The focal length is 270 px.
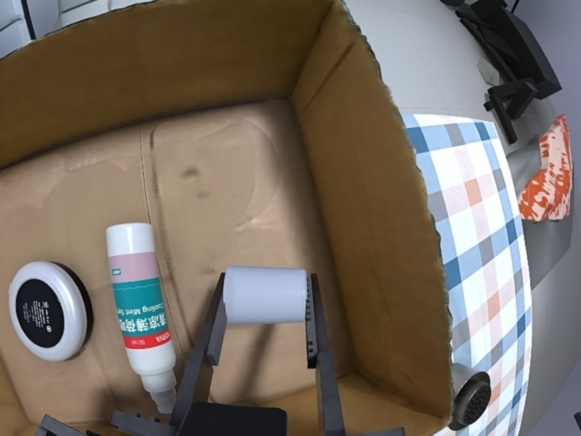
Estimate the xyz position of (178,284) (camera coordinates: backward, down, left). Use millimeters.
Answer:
(-179, 48, 81)

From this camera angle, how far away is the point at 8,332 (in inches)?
5.03

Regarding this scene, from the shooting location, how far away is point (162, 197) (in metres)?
0.185

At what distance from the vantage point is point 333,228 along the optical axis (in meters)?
0.198

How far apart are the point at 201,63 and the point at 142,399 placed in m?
0.252

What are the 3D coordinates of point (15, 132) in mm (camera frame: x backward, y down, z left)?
(-123, -66, 213)

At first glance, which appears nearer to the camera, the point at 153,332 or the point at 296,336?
the point at 153,332

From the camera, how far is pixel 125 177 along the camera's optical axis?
0.588 feet

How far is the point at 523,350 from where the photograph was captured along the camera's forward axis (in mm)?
281

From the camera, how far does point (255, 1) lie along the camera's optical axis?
11.1cm

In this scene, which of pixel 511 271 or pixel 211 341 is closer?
pixel 211 341

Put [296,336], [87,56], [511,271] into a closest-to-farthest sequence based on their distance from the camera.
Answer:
[87,56] < [296,336] < [511,271]

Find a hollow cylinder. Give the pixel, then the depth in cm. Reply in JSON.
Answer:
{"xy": [287, 287], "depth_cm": 13.6}

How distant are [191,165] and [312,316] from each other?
141 mm

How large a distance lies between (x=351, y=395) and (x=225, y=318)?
0.114 m

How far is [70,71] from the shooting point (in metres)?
0.106

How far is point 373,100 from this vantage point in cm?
12.3

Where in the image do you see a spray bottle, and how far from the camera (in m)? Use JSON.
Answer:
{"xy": [136, 324], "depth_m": 0.138}

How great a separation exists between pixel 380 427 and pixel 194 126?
247 mm
